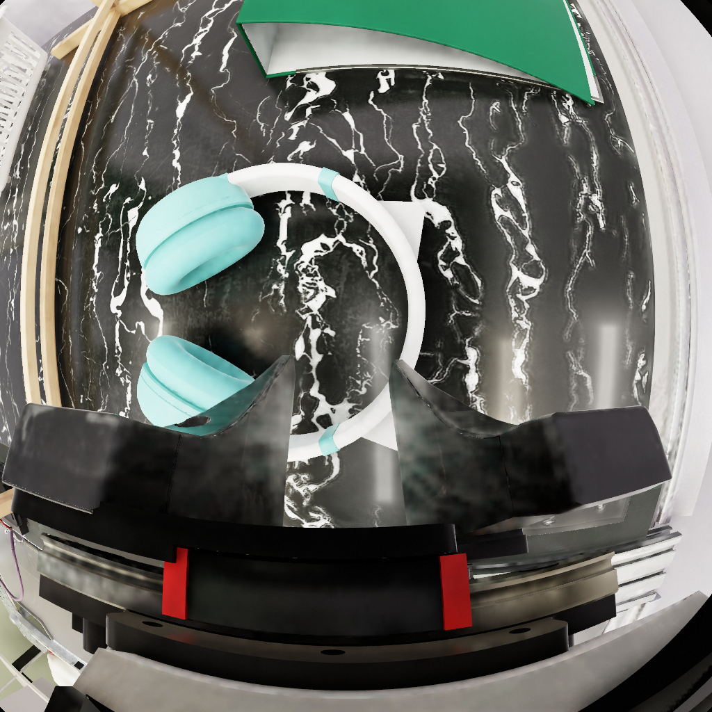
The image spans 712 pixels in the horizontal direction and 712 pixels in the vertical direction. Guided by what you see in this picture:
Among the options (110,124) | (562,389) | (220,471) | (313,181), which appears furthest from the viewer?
(110,124)

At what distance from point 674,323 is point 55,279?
0.605 meters

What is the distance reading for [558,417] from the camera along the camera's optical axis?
0.122 ft

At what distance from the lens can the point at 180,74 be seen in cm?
22.0

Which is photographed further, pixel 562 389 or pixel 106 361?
pixel 106 361

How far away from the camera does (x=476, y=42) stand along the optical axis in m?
0.162

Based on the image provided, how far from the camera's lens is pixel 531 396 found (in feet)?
0.698

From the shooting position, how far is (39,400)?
231 millimetres

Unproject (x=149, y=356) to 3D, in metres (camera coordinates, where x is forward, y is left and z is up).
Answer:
(0.172, 0.118, 0.000)

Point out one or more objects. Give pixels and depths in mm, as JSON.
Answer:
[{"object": "wooden rack", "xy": [49, 149], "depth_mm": 202}, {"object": "white plastic basket", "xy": [7, 180], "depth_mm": 256}]

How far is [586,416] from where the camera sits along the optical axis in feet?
0.122

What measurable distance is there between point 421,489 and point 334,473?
0.145m

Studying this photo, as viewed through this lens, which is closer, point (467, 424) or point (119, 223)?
point (467, 424)

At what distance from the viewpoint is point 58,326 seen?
26.0 centimetres

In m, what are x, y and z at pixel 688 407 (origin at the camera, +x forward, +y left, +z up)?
(0.215, -0.314, -0.049)

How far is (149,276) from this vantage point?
0.170m

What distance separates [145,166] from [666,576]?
0.690 m

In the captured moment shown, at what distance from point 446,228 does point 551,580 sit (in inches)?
8.38
